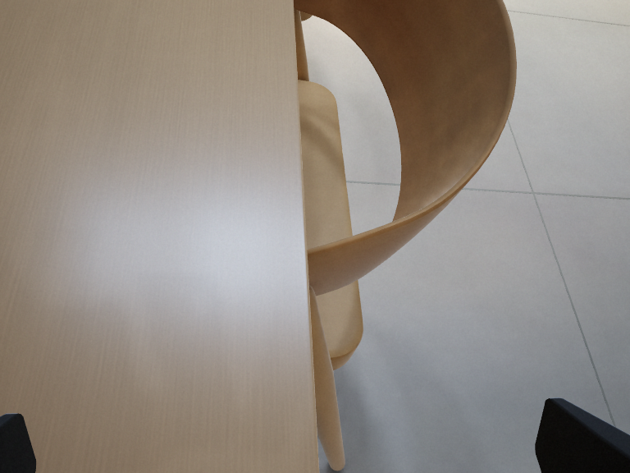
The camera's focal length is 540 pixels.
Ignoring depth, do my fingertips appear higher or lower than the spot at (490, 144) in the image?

lower

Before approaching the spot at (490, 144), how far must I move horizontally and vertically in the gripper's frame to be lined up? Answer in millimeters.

right: 148 millimetres, down: 29 millimetres

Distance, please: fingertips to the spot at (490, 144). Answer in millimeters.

340 millimetres

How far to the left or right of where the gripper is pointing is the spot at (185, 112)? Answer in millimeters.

left: 66 millimetres

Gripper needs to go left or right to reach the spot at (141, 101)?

left

